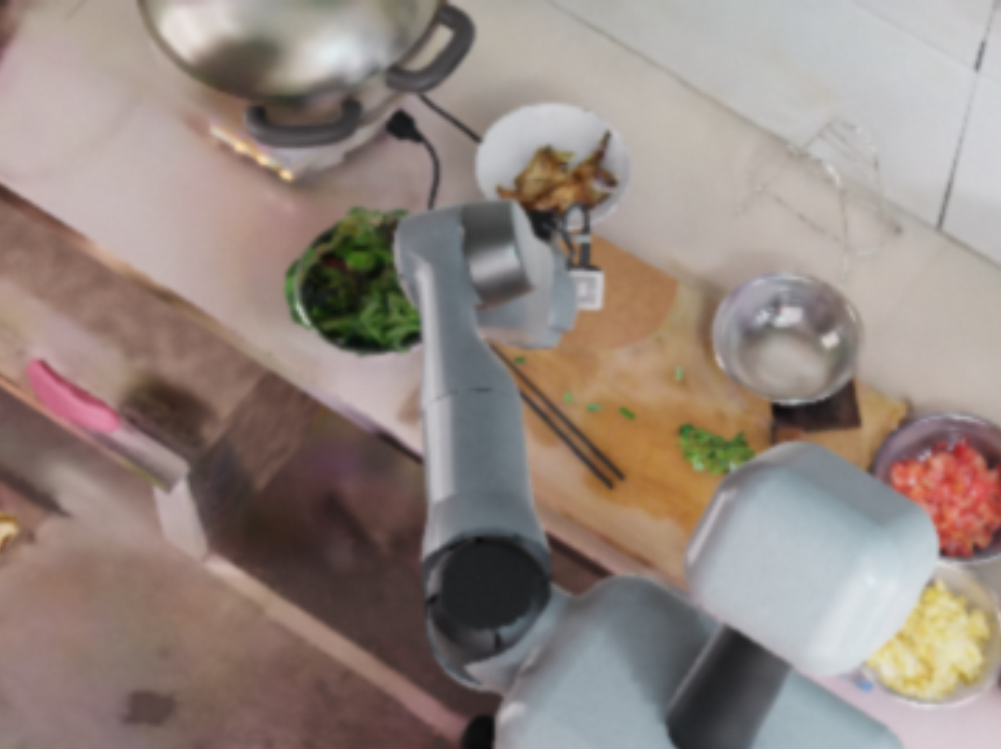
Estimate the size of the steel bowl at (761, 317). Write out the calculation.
Real span ~ 16.7 cm
Edges: (713, 336), (866, 336)
Span in pixels = 866 - 713 = 153 px
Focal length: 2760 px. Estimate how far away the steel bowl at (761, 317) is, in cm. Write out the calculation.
Distance = focal length * real span / span in pixels = 2760 * 16.7 / 153 = 301.3 cm
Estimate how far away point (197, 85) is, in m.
2.994
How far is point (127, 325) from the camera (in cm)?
358.3
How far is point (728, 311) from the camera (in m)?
3.014
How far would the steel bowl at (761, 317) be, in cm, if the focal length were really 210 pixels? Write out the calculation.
Distance = focal length * real span / span in pixels = 210 * 16.7 / 153 = 22.9 cm
